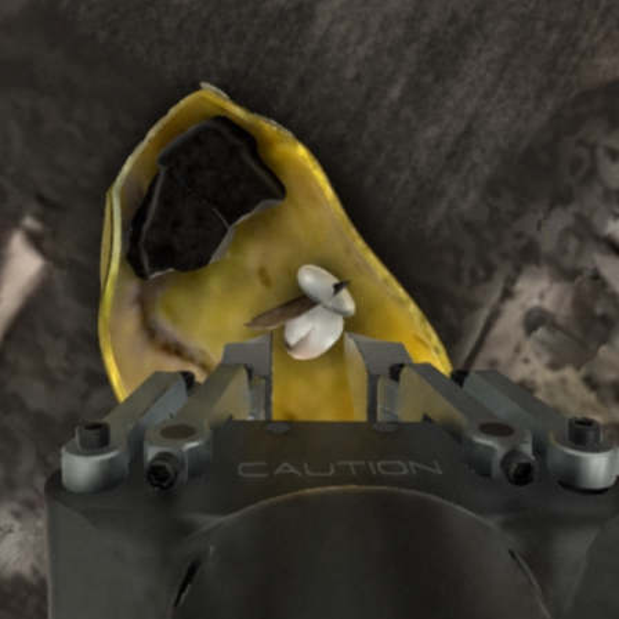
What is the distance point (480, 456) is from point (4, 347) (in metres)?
0.171

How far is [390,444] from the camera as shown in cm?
13.7

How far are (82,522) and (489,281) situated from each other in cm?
16.5

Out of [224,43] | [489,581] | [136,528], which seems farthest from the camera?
[224,43]

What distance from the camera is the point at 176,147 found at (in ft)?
0.715

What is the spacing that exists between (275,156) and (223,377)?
0.322ft

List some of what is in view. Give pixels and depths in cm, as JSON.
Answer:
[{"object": "black chunk", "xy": [242, 177], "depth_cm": 21.6}, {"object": "dead leaf", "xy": [271, 315], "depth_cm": 23.5}]

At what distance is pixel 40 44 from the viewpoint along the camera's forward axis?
0.750ft

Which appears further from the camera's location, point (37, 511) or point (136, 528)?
point (37, 511)

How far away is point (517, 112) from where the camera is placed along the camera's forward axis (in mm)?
237

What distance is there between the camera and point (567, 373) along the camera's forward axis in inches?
9.74

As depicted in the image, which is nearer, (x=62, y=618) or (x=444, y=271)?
(x=62, y=618)

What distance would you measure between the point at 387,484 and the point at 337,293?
104 mm

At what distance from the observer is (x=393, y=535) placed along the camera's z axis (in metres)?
0.084

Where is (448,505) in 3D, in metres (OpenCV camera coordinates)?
(0.017, 0.024, 0.096)

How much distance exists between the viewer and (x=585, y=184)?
0.240 metres

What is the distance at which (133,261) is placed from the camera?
0.722 feet

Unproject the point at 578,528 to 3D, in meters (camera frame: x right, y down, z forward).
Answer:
(0.039, 0.031, 0.113)
